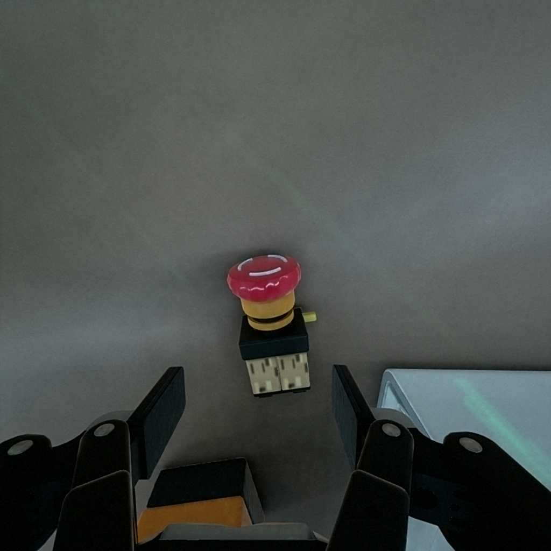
<question>Estimate the camera's range to the spot at (488, 135). Answer in cm.</question>
<answer>14.1 cm.</answer>
<question>Camera-to-spot at (269, 115) range? Answer in cm.</question>
<answer>13.8 cm.</answer>
<question>Tell me the distance from the camera to the spot at (485, 148). Answer in cm.</question>
<answer>14.3 cm.</answer>
<question>Is it the spot at (30, 459) or the spot at (383, 210) that's farther from the camera?</question>
<answer>The spot at (383, 210).</answer>
